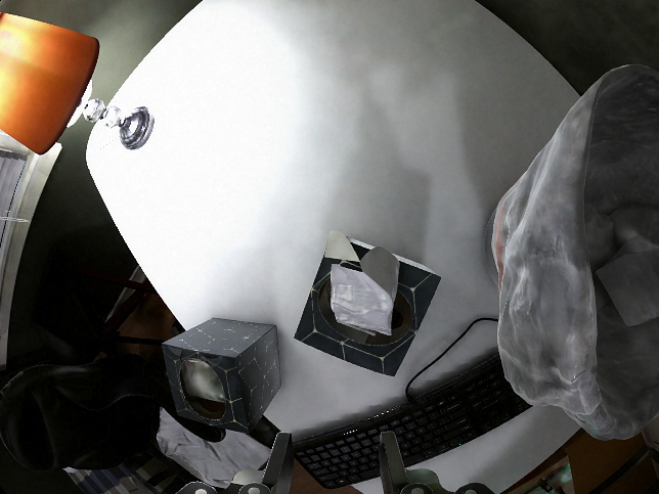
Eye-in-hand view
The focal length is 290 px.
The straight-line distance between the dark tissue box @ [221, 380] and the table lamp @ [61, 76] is 432 mm.
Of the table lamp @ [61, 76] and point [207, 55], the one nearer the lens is the table lamp @ [61, 76].
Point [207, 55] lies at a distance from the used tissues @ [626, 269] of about 694 mm.
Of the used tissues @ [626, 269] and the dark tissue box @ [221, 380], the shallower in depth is the used tissues.
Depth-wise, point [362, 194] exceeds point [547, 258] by 269 mm.
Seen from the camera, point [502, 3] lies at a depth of 315 mm.
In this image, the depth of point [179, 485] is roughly 935 mm.
